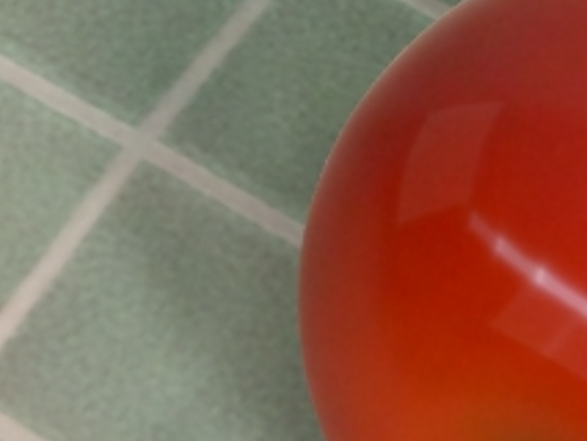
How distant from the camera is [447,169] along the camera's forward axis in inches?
13.58

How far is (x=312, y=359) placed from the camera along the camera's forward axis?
0.362 m

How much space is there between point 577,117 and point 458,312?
0.074 ft

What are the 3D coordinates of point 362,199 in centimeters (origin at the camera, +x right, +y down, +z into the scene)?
(0.7, -0.2, 35.3)

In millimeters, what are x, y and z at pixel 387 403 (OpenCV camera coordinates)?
(9, 18, 349)

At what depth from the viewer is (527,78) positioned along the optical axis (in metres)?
0.345

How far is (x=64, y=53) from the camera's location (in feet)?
1.416

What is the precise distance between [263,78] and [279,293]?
0.031m

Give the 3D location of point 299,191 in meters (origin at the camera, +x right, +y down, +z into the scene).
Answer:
(0.001, -0.004, 0.421)

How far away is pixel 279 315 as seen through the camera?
1.354 feet

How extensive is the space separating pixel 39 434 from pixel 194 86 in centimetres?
5.0

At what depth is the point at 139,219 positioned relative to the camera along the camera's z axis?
1.377 ft

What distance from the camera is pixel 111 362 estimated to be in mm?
411

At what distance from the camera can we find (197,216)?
420 millimetres

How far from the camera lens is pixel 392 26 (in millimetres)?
435
